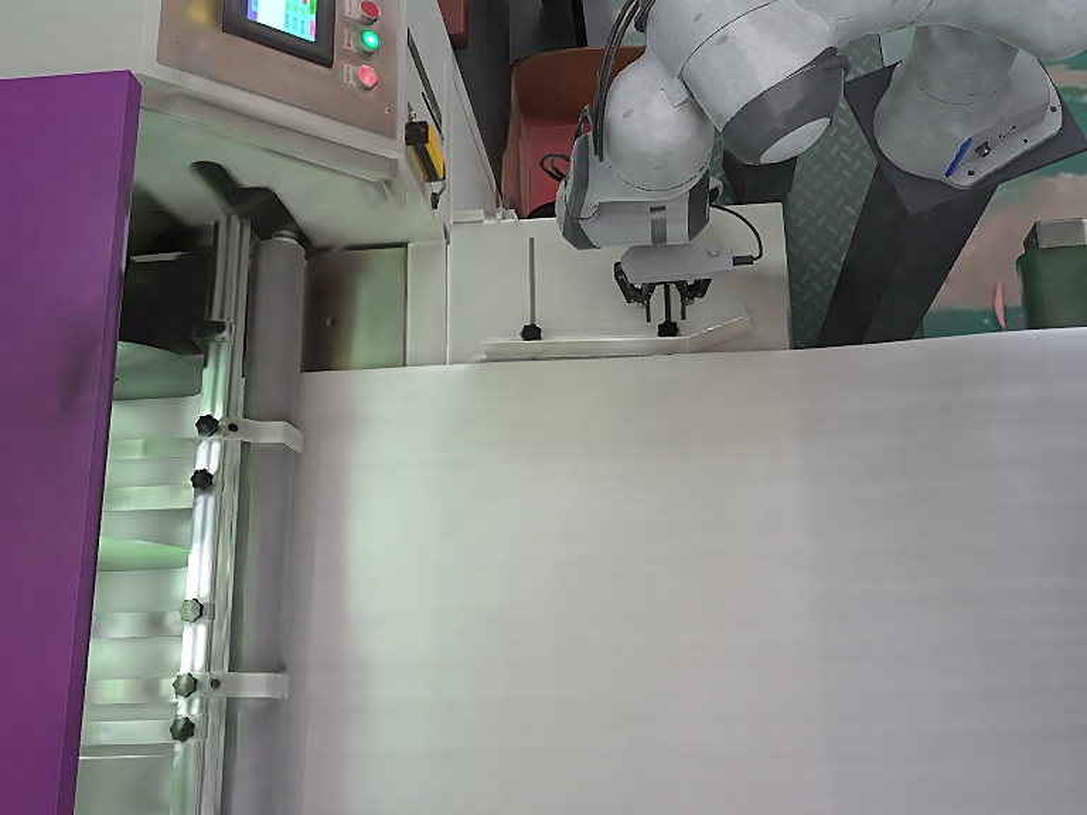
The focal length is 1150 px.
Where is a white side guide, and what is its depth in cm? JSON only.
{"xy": [579, 345], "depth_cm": 163.8}
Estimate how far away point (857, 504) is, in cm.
155.3
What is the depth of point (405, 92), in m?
1.539
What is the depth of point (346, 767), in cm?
152.9
